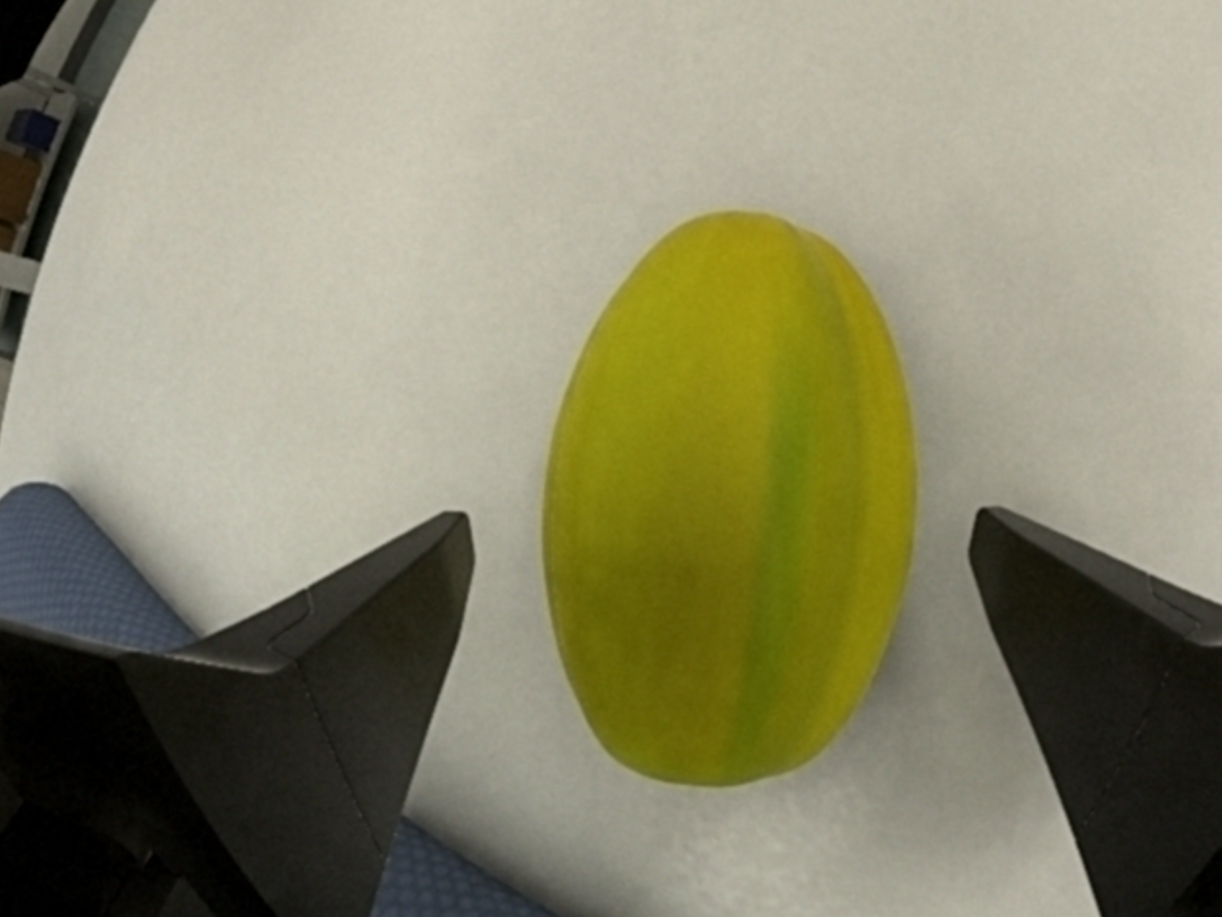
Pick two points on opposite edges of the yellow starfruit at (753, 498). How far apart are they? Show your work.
Physical span ~ 5.7 cm
Edge pixels: (544, 498), (916, 498)
Span in the image = 916 - 544 = 372 px
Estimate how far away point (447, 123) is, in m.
0.200
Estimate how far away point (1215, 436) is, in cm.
12.0
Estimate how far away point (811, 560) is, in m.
0.092
